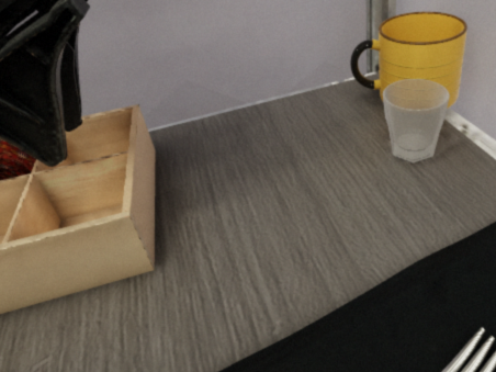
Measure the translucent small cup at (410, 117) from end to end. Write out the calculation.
Actual size ≈ 7.5 cm
Edge pixels: (401, 158), (419, 79)
Size in pixels = √((419 − 401)² + (158 − 79)²) = 81 px
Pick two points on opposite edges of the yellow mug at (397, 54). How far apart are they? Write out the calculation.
Actual size ≈ 11.1 cm
Edge pixels: (353, 49), (462, 62)
Size in pixels = √((462 − 353)² + (62 − 49)²) = 110 px
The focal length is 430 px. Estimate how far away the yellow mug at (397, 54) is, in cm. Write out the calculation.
Depth = focal length × actual size / size in pixels = 430 × 11.1 / 110 = 43.4 cm
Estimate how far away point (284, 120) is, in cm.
47.2
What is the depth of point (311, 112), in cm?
48.0
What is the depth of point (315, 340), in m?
0.25
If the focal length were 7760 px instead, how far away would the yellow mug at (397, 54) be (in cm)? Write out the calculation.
Depth = focal length × actual size / size in pixels = 7760 × 11.1 / 110 = 783.1 cm
